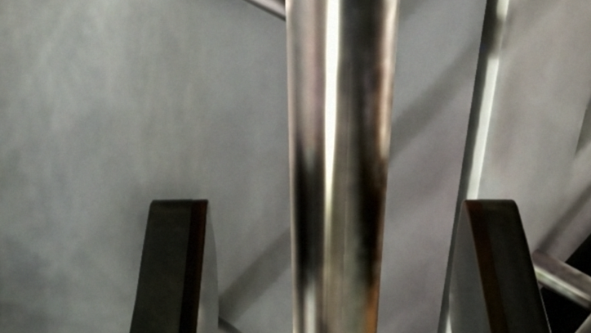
Should the hand be moved left or right to match up with the point at (506, 42)? Right.
Should the hand be moved left or right to match up with the point at (562, 126)? Right.
